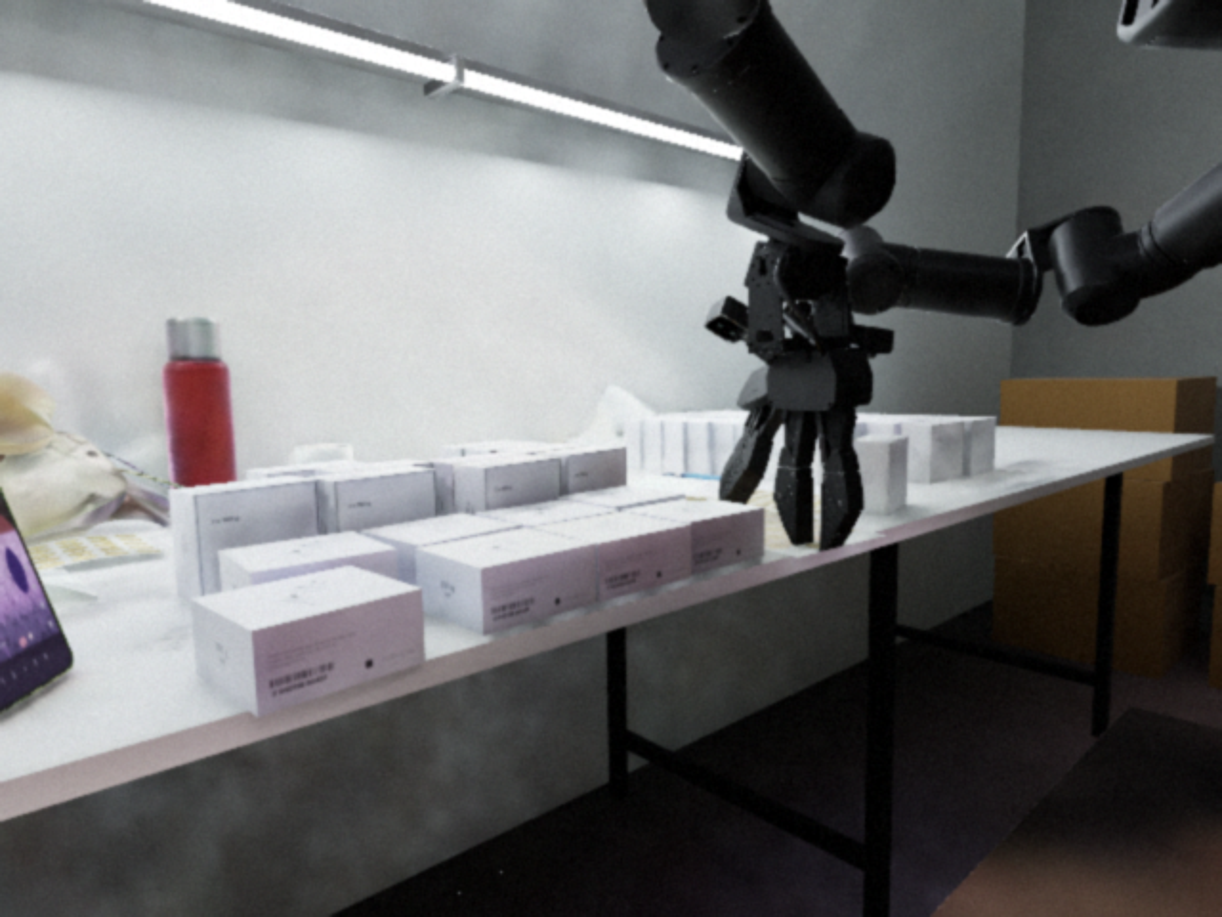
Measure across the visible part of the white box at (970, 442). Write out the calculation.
Actual size ≈ 9.2 cm
Opposite edges: (970, 416), (970, 475)
Apparent size = 475 - 416 = 59 px
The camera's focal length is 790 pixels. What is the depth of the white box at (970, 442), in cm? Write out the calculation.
Distance from the camera = focal length · actual size / apparent size = 790 · 9.2 / 59 = 123.2 cm
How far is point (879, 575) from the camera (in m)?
1.222
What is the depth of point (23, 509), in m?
0.841
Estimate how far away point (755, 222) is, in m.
0.705
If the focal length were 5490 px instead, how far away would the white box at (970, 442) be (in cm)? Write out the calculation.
Distance from the camera = focal length · actual size / apparent size = 5490 · 9.2 / 59 = 856.1 cm
